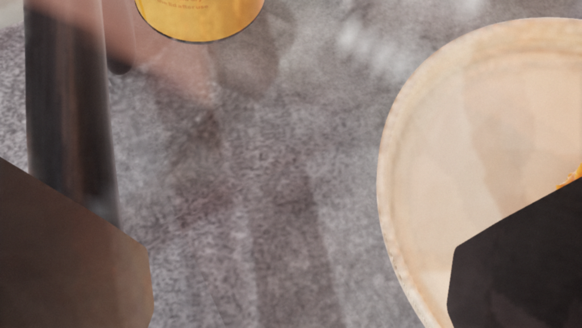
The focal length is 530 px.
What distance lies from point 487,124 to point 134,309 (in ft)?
0.70

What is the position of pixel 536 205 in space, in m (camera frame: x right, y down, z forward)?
(0.025, 0.004, 0.055)

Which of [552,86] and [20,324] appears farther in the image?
[552,86]

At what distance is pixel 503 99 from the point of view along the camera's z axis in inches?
10.09

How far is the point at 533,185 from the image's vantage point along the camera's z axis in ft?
0.78

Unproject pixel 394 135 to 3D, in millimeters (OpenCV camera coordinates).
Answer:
(46, -13, 238)

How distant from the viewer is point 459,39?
0.806 ft

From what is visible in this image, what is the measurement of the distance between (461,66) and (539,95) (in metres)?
0.04

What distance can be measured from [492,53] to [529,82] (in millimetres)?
23

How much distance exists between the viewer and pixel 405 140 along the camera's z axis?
242mm

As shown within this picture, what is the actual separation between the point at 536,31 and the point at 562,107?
0.127 ft

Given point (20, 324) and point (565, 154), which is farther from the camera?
point (565, 154)

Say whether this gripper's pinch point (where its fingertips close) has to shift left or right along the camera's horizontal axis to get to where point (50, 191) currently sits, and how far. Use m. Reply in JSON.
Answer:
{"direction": "left", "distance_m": 0.024}

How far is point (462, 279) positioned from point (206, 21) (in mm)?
201

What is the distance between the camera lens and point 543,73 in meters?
0.26

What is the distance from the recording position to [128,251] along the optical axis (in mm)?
71

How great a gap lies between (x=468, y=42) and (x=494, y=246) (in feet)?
0.67

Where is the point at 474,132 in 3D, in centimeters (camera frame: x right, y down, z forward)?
(8.6, -1.4, 24.8)

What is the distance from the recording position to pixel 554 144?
0.812 ft

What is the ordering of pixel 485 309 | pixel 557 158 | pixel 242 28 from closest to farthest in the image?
pixel 485 309, pixel 557 158, pixel 242 28

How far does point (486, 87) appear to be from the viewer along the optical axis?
259mm

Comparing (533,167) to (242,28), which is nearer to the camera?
(533,167)

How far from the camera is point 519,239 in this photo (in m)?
0.06

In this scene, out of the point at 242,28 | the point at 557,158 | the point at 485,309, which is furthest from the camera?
the point at 242,28

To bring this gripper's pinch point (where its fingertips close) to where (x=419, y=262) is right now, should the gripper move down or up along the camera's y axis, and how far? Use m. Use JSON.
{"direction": "down", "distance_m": 0.023}

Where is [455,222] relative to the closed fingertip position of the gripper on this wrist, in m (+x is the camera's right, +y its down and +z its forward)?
(0.069, 0.008, 0.146)

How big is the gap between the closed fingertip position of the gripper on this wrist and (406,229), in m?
0.15
